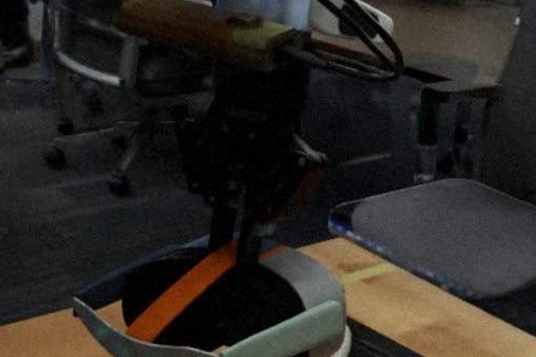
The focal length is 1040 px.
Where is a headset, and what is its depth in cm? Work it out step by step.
Pixel: (270, 347)
Edge pixels: (73, 299), (345, 319)
Size in pixels = sqrt((345 - 73)^2 + (319 - 299)^2) = 273 px
True size: about 20.9 cm
Distance = focal length * true size / size in pixels = 1040 * 20.9 / 273 = 79.6 cm
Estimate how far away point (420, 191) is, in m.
2.338
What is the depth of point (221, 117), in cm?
79.6
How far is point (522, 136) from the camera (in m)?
2.418
